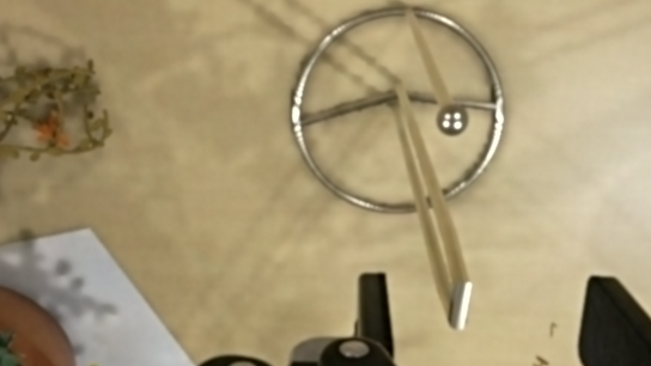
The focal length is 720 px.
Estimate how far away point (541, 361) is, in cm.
52.9
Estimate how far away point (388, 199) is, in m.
0.482
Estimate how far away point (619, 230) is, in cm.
48.9
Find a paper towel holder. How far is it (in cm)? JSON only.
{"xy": [457, 312], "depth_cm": 19.7}
